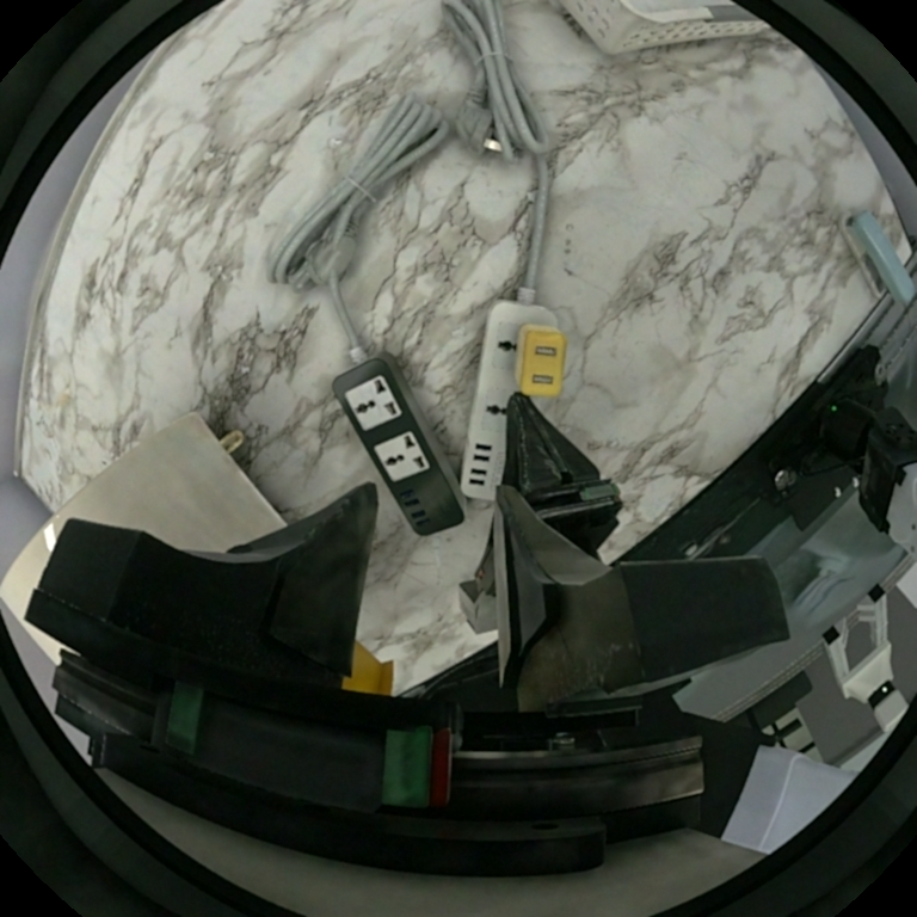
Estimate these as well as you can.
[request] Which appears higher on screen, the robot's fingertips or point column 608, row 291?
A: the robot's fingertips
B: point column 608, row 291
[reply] B
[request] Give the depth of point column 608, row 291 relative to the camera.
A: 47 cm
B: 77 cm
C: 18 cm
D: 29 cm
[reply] D
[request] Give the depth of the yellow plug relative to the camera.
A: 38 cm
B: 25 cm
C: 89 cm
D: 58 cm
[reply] B
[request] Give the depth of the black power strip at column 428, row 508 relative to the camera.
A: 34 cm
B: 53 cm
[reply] A
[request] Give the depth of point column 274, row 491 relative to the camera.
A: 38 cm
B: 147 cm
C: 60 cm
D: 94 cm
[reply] A
